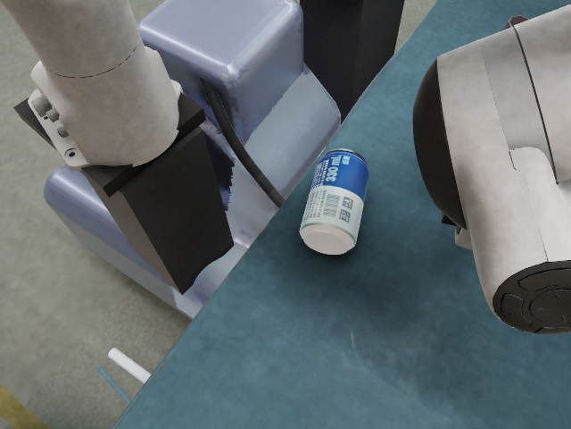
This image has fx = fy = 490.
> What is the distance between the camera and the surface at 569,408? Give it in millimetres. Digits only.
482
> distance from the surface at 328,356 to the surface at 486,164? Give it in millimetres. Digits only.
309
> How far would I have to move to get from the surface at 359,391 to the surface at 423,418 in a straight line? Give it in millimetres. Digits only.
65
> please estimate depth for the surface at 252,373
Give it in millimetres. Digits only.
510
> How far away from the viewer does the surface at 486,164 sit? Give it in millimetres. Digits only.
269
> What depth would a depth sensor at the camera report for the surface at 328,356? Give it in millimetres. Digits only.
516
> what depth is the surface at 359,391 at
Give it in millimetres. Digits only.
497
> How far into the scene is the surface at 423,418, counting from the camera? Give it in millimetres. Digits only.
482
